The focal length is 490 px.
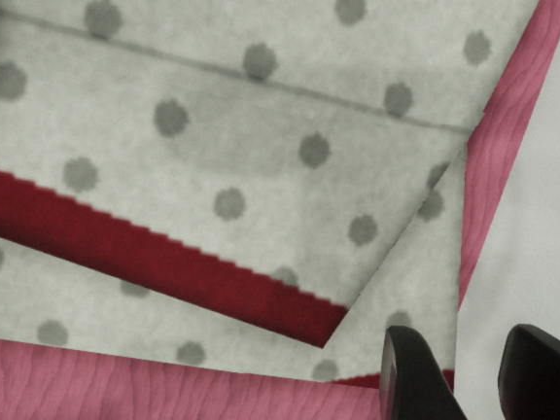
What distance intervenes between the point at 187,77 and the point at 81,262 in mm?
52

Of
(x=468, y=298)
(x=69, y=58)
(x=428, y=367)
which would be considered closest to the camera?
(x=428, y=367)

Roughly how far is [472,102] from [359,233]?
0.046 m

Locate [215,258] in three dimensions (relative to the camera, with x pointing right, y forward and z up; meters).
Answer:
(-0.017, 0.127, -0.012)

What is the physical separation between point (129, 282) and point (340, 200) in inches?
2.30

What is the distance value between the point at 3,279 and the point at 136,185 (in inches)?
1.64

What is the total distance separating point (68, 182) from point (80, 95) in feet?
0.067

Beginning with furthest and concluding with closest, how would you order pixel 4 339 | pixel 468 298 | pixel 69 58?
pixel 468 298 > pixel 4 339 > pixel 69 58

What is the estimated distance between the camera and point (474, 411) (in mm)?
254

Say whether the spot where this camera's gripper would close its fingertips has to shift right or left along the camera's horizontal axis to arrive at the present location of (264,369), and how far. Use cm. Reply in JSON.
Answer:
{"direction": "left", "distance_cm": 4.6}

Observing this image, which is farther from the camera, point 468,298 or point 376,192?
point 468,298

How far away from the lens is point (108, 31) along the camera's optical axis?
0.112 m

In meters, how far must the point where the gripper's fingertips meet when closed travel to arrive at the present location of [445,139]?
0.055

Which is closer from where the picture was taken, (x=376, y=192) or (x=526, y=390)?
(x=526, y=390)

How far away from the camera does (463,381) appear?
25.0 centimetres

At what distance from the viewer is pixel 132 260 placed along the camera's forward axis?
124mm

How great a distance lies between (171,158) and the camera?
12.0 centimetres

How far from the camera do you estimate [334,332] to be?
140 millimetres

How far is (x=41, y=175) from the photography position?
0.118 metres

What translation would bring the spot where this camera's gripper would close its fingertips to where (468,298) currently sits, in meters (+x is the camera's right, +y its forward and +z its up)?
(0.052, 0.127, -0.010)

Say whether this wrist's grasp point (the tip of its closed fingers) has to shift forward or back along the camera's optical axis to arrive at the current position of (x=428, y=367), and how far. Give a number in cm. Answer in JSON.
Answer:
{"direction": "back", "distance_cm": 2.6}

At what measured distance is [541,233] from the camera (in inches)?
9.46

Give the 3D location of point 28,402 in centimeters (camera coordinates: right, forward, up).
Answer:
(-7.1, 14.1, -5.4)

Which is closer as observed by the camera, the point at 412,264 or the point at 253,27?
the point at 253,27

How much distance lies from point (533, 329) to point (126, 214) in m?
0.099

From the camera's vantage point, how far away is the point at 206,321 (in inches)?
5.30

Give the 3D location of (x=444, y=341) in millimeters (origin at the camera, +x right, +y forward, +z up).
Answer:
(49, 146, -40)
